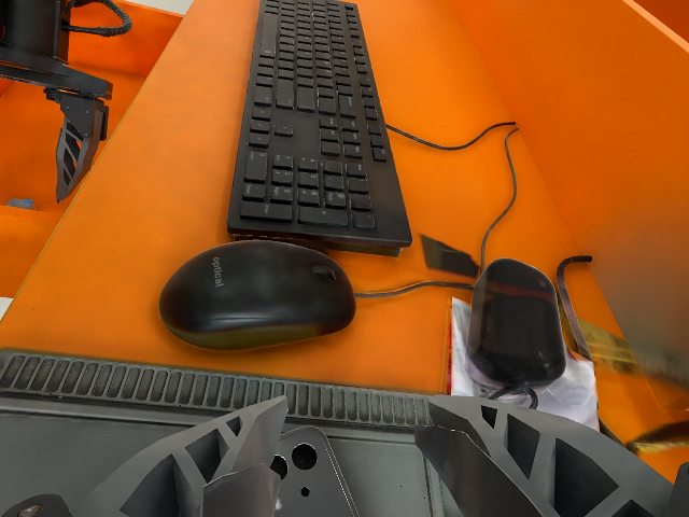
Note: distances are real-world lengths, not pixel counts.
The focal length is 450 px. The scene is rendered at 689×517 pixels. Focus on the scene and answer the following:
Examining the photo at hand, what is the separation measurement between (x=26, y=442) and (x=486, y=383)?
22.5 cm

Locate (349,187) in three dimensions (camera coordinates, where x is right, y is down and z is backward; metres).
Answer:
(0.004, -0.052, -0.329)

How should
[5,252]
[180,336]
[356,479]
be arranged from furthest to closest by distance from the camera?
[5,252], [180,336], [356,479]

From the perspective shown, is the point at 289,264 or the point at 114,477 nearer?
the point at 114,477

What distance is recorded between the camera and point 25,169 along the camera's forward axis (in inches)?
18.18

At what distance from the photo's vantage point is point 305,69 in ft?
1.44

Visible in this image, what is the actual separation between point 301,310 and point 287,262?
0.092 feet

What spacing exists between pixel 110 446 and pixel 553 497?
0.612 ft

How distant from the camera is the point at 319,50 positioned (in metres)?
0.48

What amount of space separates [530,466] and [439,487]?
147 mm

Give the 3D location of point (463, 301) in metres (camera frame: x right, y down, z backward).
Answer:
(0.082, 0.029, -0.309)

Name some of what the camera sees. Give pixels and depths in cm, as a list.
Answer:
- black computer mouse (196, 301): 23.1 cm
- black keyboard (322, 126): 37.9 cm
- black case (519, 361): 24.2 cm

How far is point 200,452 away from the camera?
0.09 meters

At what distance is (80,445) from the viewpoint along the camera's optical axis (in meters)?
0.20

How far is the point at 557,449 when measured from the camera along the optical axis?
82 mm

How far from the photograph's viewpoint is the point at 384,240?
30.4 centimetres

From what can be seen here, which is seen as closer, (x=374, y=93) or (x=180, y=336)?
(x=180, y=336)

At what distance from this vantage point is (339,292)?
259 mm
